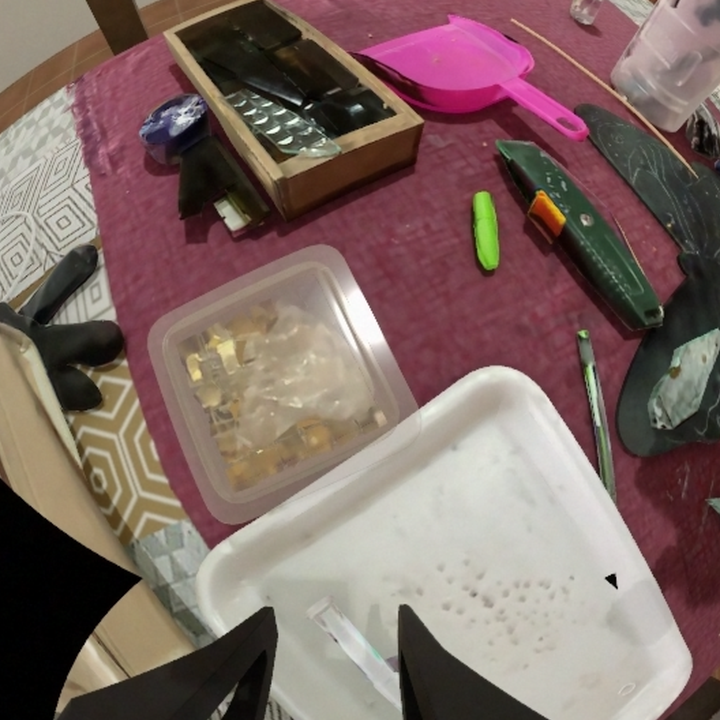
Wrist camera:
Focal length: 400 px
Prompt: distance from camera to the green pen near x=486, y=209? Give it in mm. Digits only.
Response: 216

Prompt: depth from camera for the spot at pixel x=544, y=587
Give it in mm. Digits only.
Response: 181

Prompt: What's the spatial distance between the wooden box near x=307, y=190 and the dark rectangular slab near x=315, y=74? Give it in mm. Digits only.
Response: 94

